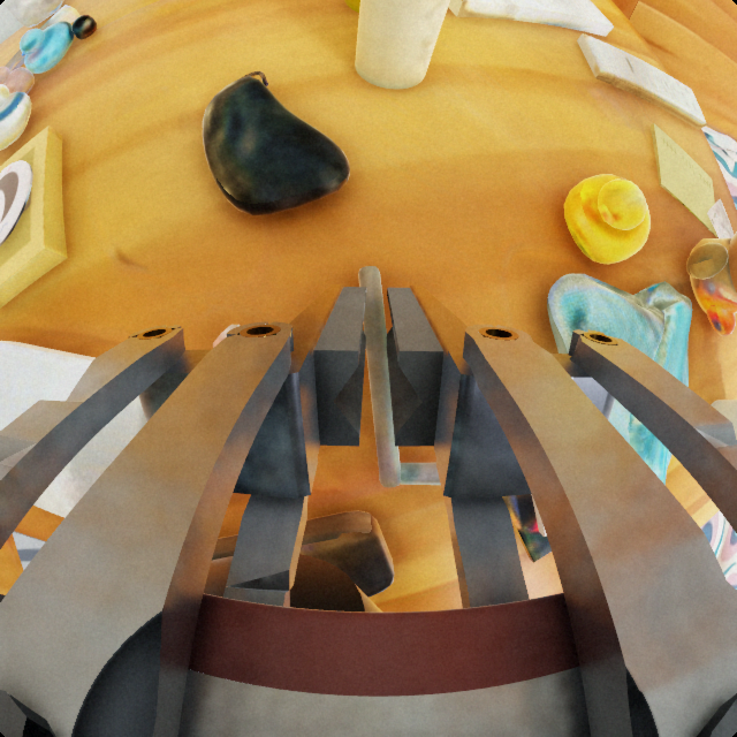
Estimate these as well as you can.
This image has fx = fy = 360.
Q1. Straight-line distance, the spot at <675, 394> to the yellow paper slip located at <683, 184>? (in millimetres)
A1. 269

Q2. Identify whichever of the yellow paper slip located at <683, 184> and the yellow rubber duck located at <612, 205> lies farther from the camera.
A2. yellow paper slip

Q3. Depth-wise, the white remote control located at <632, 78> or the black pouch located at <237, 147>: which comes first?
A3. black pouch

